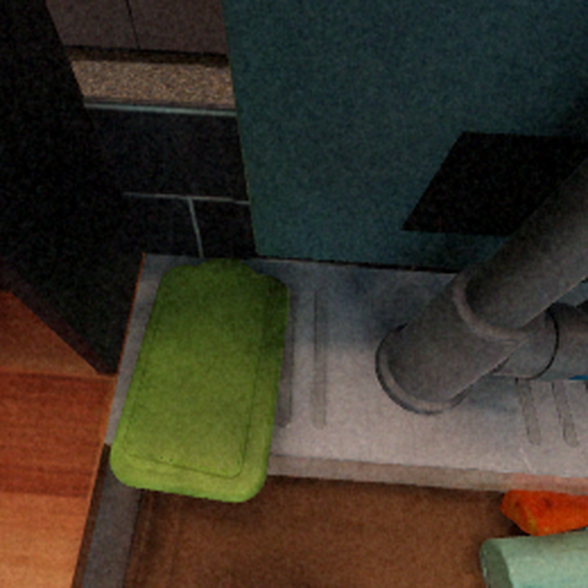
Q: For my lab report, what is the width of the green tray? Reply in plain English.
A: To fit around the green tray, the fingers should spread 7.3cm.
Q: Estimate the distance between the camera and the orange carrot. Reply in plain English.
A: The estimated depth of the orange carrot from the camera is 23.1cm.
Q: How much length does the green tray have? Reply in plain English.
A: Tip to tip, the green tray measures about 12.7cm.
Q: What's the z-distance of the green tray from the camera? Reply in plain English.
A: Seen from the camera, the green tray lies at a depth of 20.1cm.
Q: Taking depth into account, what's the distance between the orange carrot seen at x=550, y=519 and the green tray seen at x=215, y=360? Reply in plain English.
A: The 3D distance between the orange carrot seen at x=550, y=519 and the green tray seen at x=215, y=360 comes to 21.7cm.
